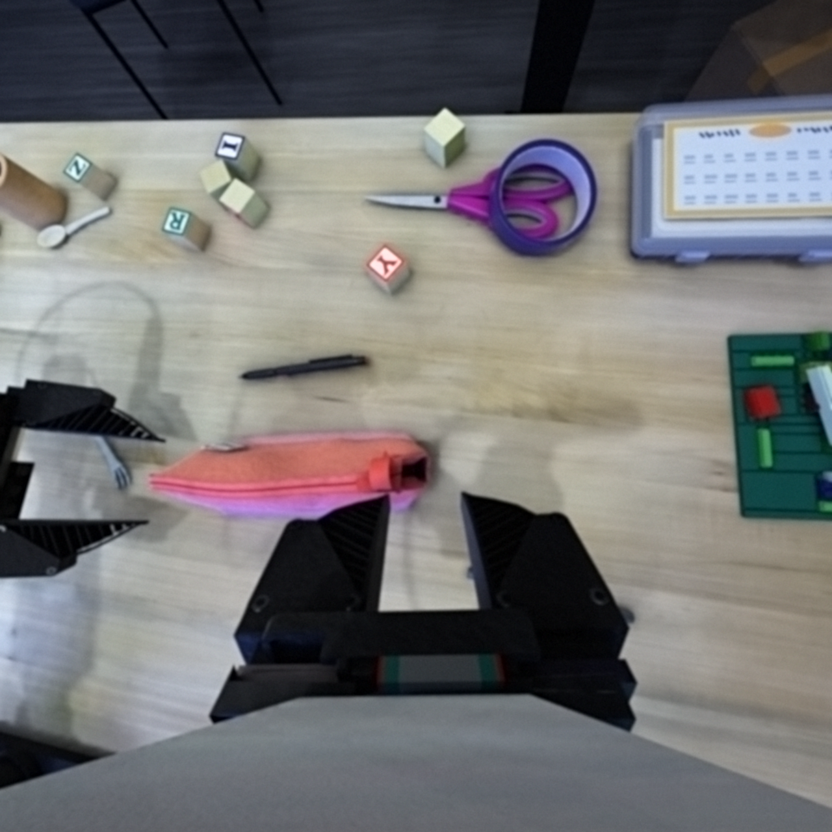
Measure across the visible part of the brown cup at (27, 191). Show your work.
Actual size ~ 5.5 cm
Edge pixels: (11, 217), (37, 177)
Size in pixels = sqrt((37 - 11)**2 + (217 - 177)**2) = 48 px
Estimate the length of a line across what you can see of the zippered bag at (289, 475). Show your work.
Actual size ~ 8.0 cm
Edge pixels: (287, 434), (291, 516)
Size in pixels = sqrt((291 - 287)**2 + (516 - 434)**2) = 82 px
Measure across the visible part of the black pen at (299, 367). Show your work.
Actual size ~ 13.3 cm
Edge pixels: (235, 377), (357, 359)
Size in pixels = sqrt((357 - 235)**2 + (377 - 359)**2) = 123 px
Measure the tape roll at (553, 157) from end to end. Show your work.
Actual size ~ 9.2 cm
Edge pixels: (496, 175), (588, 221)
Size in pixels = sqrt((588 - 496)**2 + (221 - 175)**2) = 103 px
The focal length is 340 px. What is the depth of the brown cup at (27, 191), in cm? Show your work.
Depth = focal length * actual size / size in pixels = 340 * 5.5 / 48 = 39.0 cm
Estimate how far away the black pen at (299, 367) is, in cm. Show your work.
Depth = focal length * actual size / size in pixels = 340 * 13.3 / 123 = 36.8 cm
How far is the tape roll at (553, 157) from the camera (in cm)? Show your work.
Depth = focal length * actual size / size in pixels = 340 * 9.2 / 103 = 30.4 cm
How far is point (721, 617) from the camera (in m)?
0.288
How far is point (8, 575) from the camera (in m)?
0.257
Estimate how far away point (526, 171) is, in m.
0.341
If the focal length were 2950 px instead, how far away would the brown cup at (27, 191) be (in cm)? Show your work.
Depth = focal length * actual size / size in pixels = 2950 * 5.5 / 48 = 338.0 cm
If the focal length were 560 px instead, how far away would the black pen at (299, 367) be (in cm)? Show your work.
Depth = focal length * actual size / size in pixels = 560 * 13.3 / 123 = 60.6 cm
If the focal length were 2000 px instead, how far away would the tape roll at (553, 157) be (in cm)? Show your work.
Depth = focal length * actual size / size in pixels = 2000 * 9.2 / 103 = 178.6 cm
